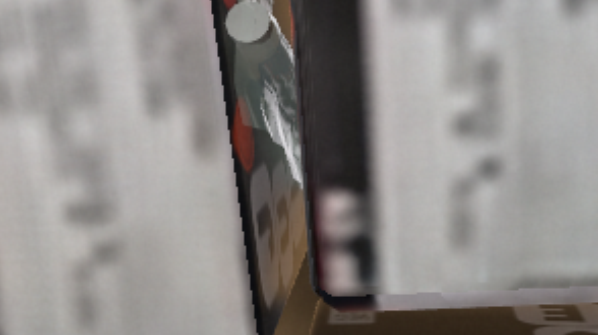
range the spot at (546, 53) to the spot at (340, 283) (cm) = 2.8
the spot at (479, 224) depth from viewpoint (cm) = 8.1
the spot at (328, 47) depth (from camera) (cm) = 8.0
straight-line distance the spot at (479, 224) to the spot at (68, 254) (cm) = 3.8
depth at the spot at (424, 277) (cm) = 8.3
